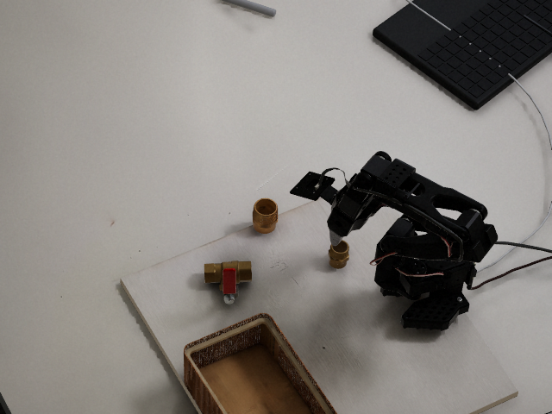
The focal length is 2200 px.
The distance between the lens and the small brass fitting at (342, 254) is 283 centimetres.
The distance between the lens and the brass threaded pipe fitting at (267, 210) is 289 centimetres.
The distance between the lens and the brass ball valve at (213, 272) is 280 centimetres.
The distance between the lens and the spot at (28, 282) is 282 centimetres.
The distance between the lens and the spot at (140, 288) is 281 centimetres.
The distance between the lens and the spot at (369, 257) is 287 centimetres.
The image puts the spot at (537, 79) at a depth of 311 centimetres.
